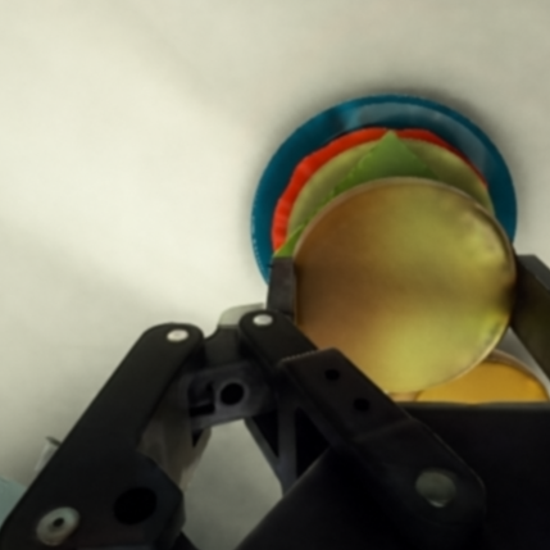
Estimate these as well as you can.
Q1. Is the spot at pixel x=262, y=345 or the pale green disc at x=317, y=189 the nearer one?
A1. the spot at pixel x=262, y=345

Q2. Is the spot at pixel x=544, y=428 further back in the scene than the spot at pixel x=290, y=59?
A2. no

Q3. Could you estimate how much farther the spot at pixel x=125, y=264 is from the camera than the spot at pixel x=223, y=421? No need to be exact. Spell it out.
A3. ten centimetres

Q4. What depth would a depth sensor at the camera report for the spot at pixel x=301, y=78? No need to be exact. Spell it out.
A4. nineteen centimetres

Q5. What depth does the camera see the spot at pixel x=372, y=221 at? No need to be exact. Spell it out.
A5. fifteen centimetres

